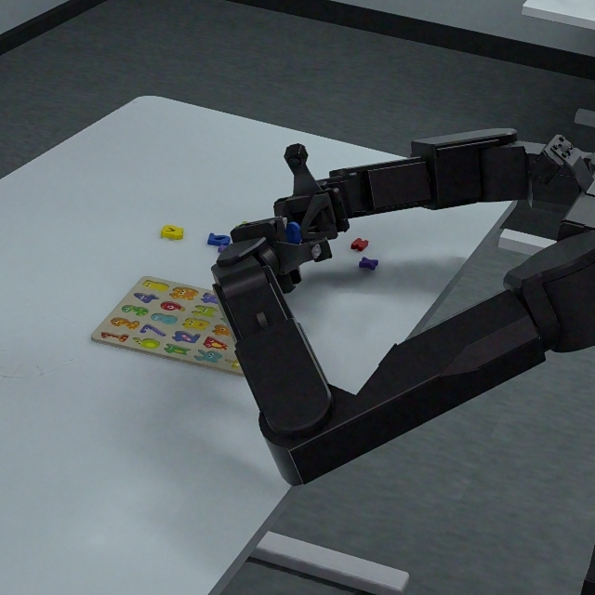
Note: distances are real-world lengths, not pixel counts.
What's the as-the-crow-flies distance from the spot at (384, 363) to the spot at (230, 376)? Roughly 0.34 m
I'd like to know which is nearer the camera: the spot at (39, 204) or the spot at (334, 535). The spot at (39, 204)
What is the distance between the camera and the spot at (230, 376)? Roughly 2.21 m
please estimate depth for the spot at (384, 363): Roughly 1.92 m
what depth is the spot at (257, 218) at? Roughly 2.71 m
